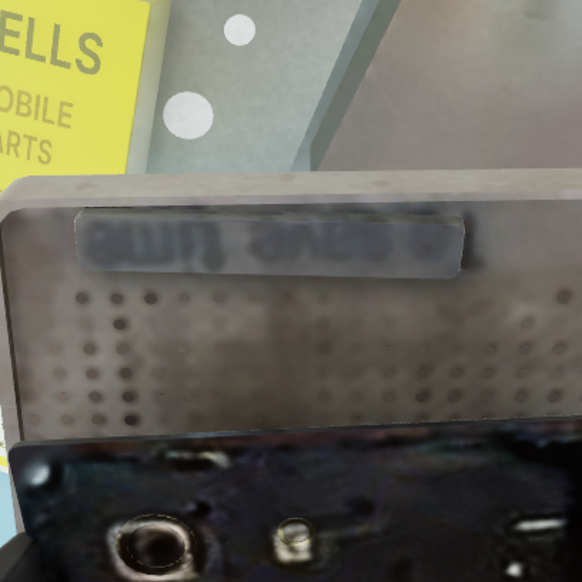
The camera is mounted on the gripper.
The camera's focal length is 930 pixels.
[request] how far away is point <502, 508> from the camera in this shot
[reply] About 102mm
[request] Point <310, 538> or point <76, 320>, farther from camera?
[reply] Point <76, 320>
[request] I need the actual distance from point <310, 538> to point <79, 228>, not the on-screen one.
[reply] About 47mm
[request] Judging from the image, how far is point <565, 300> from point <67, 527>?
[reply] About 68mm
